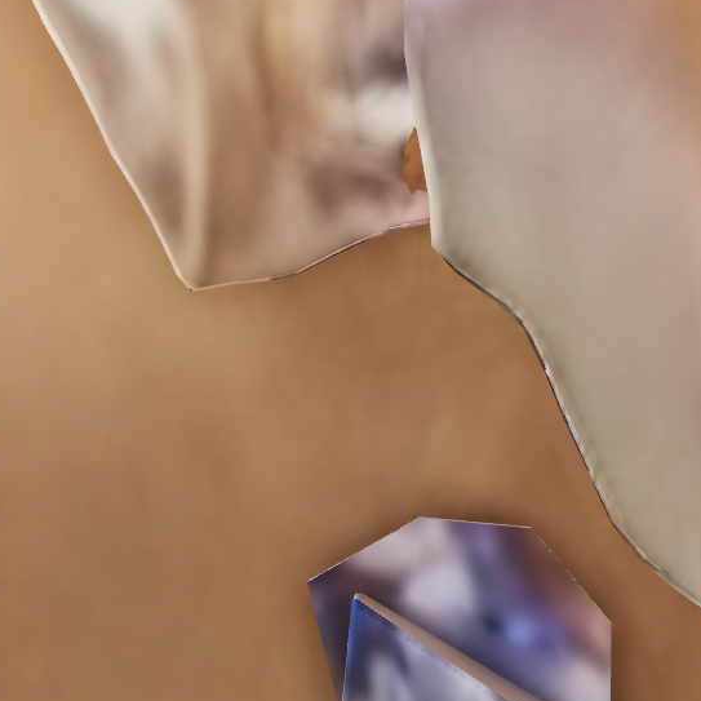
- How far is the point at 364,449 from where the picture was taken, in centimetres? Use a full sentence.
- Relative to the camera, the point at 364,449 sits at a depth of 20.7 centimetres.
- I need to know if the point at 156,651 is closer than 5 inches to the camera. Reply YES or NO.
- NO
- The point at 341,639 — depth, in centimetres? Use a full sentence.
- The point at 341,639 appears at a camera distance of 17.8 centimetres.
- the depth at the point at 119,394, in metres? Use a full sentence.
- Measured from the camera, the point at 119,394 is 0.225 metres away.
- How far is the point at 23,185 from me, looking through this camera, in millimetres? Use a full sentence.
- The camera is separated from the point at 23,185 by 243 millimetres.
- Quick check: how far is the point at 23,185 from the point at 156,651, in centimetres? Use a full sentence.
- Taking depth into account, the point at 23,185 and the point at 156,651 are 14.6 centimetres apart.
